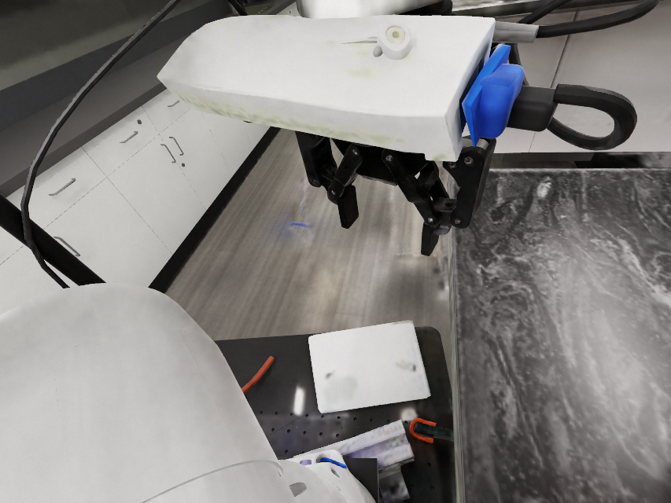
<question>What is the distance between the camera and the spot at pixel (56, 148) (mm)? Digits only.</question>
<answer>1292</answer>
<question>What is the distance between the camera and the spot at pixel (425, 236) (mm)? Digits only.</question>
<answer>241</answer>
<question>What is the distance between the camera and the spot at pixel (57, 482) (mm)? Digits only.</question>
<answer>78</answer>
